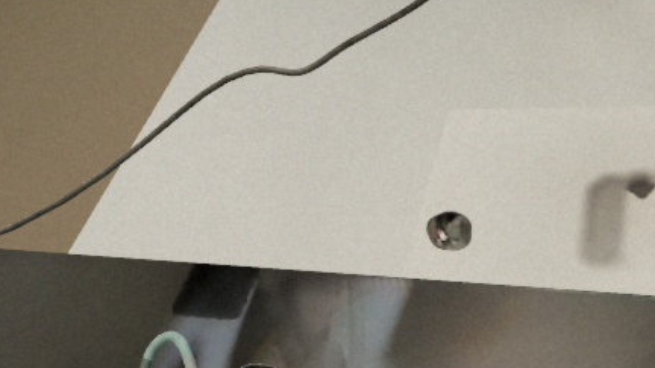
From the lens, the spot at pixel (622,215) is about 1.27 m away.
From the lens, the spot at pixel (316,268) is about 1.43 m away.
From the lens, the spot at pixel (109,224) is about 1.71 m away.
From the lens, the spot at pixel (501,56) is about 1.63 m away.
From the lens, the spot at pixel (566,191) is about 1.35 m away.
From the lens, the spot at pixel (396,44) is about 1.77 m away.
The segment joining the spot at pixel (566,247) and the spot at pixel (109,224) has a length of 0.96 m.
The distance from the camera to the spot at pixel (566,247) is 1.27 m.
